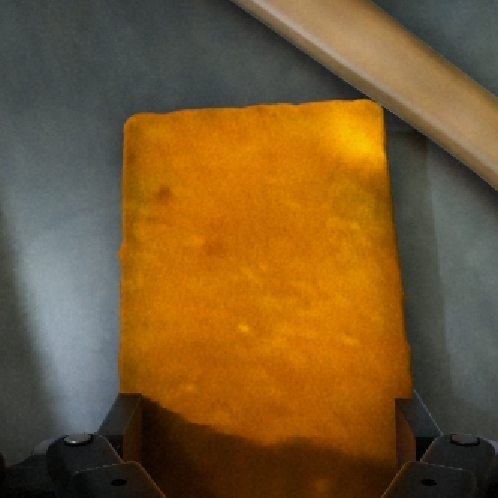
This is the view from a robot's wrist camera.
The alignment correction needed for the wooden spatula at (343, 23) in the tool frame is 1.0 inches right and 4.3 inches up.
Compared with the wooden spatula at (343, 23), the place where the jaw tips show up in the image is lower.
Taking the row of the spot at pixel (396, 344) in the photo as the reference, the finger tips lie below it.
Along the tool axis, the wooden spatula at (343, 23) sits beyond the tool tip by 1.9 inches.
